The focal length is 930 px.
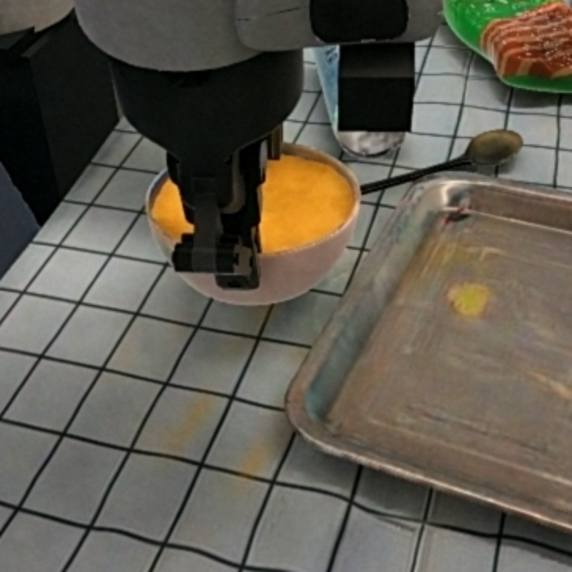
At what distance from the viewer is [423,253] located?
22.63 inches

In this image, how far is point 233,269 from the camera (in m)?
0.365

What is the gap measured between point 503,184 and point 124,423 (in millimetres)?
287

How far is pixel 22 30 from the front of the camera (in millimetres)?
823

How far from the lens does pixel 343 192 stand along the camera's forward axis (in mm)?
519

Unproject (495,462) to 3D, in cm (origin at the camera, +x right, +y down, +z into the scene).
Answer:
(10.0, 8.4, 45.1)

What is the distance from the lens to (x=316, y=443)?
0.441 meters

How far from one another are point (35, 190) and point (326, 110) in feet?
1.137

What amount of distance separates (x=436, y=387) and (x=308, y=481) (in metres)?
0.089

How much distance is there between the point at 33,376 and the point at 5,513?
89 millimetres

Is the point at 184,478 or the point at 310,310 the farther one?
the point at 310,310

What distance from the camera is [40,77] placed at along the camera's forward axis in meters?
0.836

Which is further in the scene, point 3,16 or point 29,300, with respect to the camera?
point 3,16

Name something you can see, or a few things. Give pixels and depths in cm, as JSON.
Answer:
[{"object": "black spoon", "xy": [498, 143], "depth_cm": 65.7}, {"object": "snack bag", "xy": [508, 27], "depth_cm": 71.5}]

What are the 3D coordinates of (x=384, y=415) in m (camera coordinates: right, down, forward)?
(0.049, 0.065, 0.475)

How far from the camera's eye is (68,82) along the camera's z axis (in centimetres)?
88.6

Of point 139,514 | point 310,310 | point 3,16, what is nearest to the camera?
point 139,514

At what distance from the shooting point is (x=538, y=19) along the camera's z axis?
72.4 centimetres
